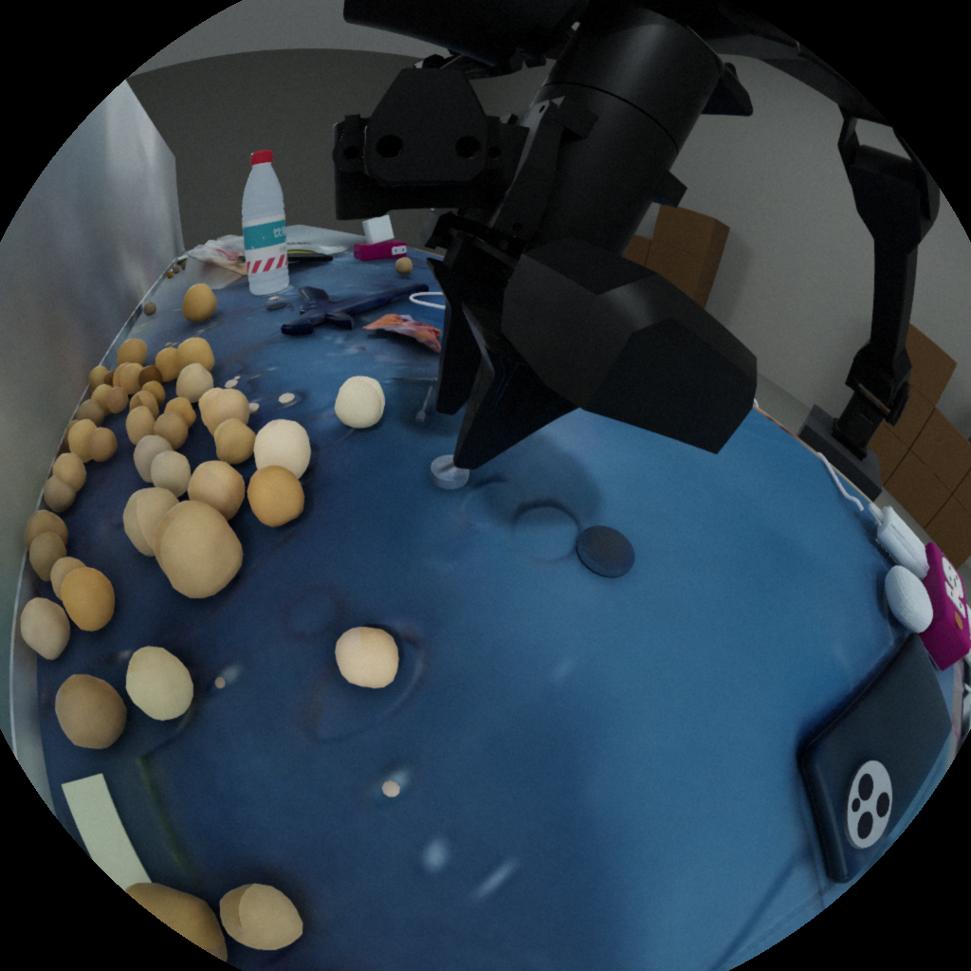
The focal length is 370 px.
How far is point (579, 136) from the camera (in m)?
0.07
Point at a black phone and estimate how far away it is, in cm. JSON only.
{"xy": [812, 750], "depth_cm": 8.6}
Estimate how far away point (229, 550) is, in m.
0.13
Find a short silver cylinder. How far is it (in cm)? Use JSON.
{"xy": [442, 477], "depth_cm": 18.5}
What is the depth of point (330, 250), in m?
0.64
